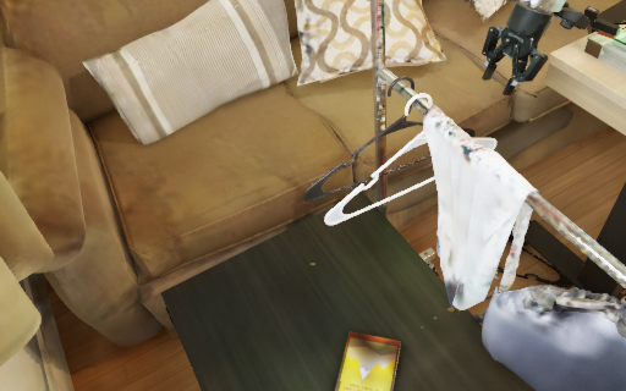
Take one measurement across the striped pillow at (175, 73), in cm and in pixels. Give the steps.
True span ≈ 57.5 cm
Opposite edges: (113, 103), (287, 21)
Span in the image = √((287 - 113)² + (103 - 21)²) = 192 px
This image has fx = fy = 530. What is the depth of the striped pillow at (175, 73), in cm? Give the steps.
Depth = focal length × true span / span in the image = 530 × 57.5 / 192 = 158.7 cm
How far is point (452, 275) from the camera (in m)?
1.029
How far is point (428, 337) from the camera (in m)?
1.075
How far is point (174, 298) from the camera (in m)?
1.201
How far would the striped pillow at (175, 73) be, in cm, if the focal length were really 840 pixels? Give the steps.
Depth = focal length × true span / span in the image = 840 × 57.5 / 192 = 251.6 cm
